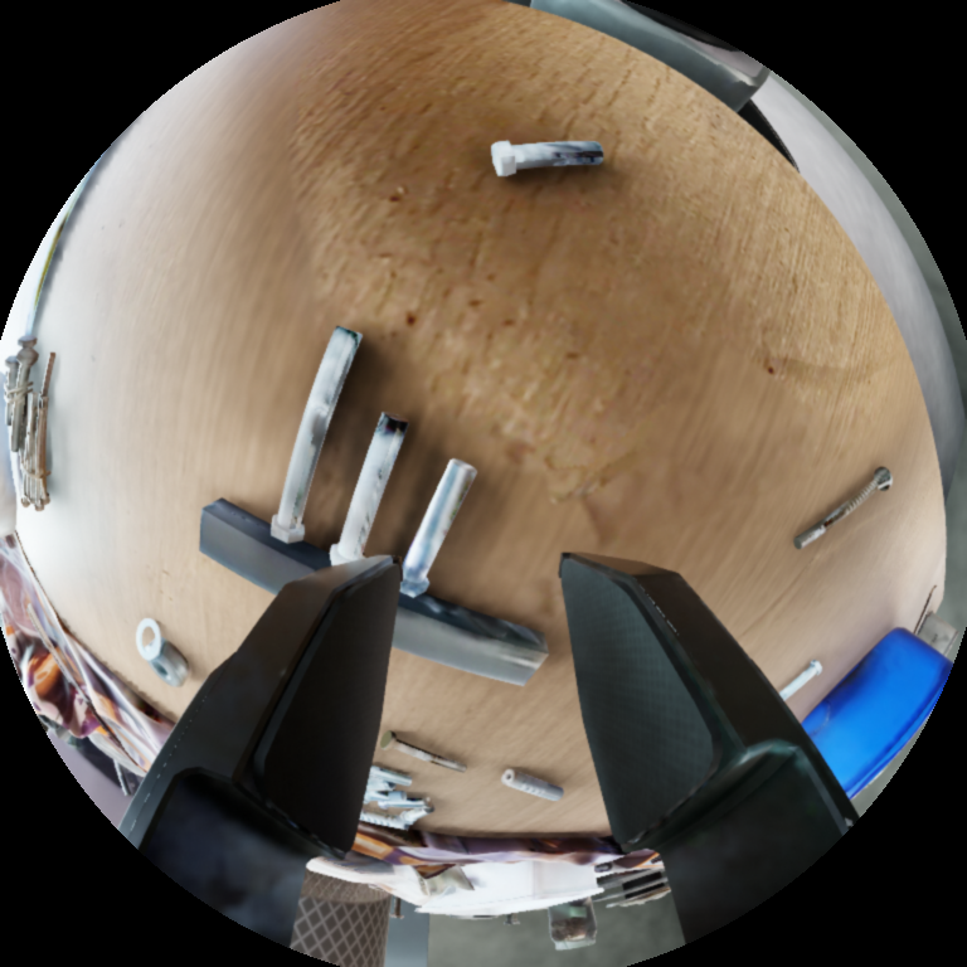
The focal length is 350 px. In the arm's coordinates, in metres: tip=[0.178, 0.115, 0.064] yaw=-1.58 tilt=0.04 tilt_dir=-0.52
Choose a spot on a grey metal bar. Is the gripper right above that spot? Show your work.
Grey metal bar: pixel (525, 647)
Spot straight below the gripper: (484, 511)
Offset right in the image ~ 0.012 m
Offset up in the image ~ -0.041 m
Image right, in the arm's axes = (cos(yaw), sin(yaw)) = (cos(-1.58), sin(-1.58)) = (-0.009, -1.000)
Image up, in the arm's axes = (-sin(yaw), cos(yaw)) = (1.000, -0.009)
Move = offset right * image right + offset up * image up = 0.012 * (-0.009, -1.000) + (-0.041) * (1.000, -0.009) = (-0.041, -0.012) m
Goal = tip + move = (0.178, 0.115) + (-0.041, -0.012) = (0.137, 0.103) m
Distance to move = sqrt((-0.041)**2 + (-0.012)**2) = 0.043 m
Lined up (within 0.02 m)? 0.043 >= 0.02, so no
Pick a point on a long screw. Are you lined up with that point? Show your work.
Long screw: pixel (868, 490)
Spot straight below the gripper: (484, 511)
Offset right in the image ~ 0.185 m
Offset up in the image ~ 0.006 m
Image right, in the arm's axes = (cos(yaw), sin(yaw)) = (cos(-1.58), sin(-1.58)) = (-0.009, -1.000)
Image up, in the arm's axes = (-sin(yaw), cos(yaw)) = (1.000, -0.009)
Move = offset right * image right + offset up * image up = 0.185 * (-0.009, -1.000) + 0.006 * (1.000, -0.009) = (0.004, -0.185) m
Goal = tip + move = (0.178, 0.115) + (0.004, -0.185) = (0.182, -0.070) m
Distance to move = sqrt(0.004**2 + (-0.185)**2) = 0.185 m
Lined up (within 0.02 m)? 0.185 >= 0.02, so no
